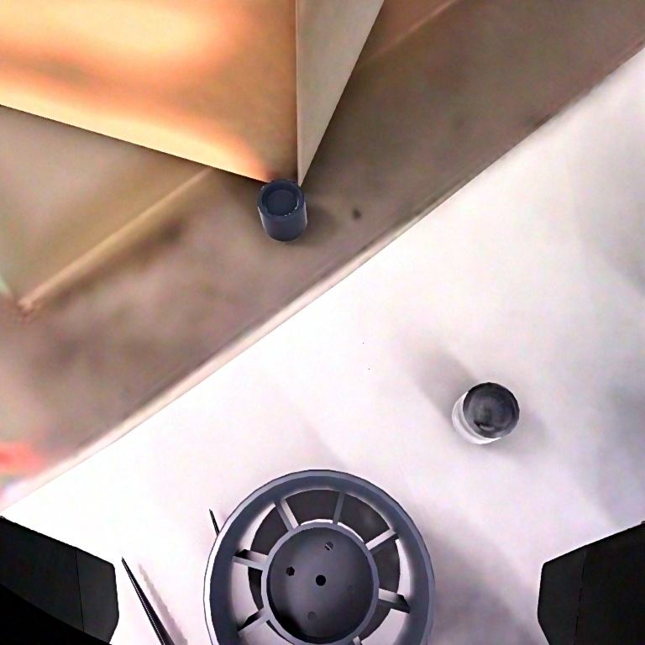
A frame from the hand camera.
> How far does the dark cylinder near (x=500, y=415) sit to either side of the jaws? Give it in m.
0.057 m right.
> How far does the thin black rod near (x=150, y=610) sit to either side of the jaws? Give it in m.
0.054 m left.
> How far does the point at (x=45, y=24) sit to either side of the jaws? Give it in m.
0.087 m left.
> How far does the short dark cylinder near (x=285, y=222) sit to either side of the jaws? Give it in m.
0.014 m left.
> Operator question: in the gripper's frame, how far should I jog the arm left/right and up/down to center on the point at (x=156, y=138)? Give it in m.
0.066 m left, 0.086 m up.
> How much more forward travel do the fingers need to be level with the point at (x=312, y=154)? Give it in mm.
144 mm.
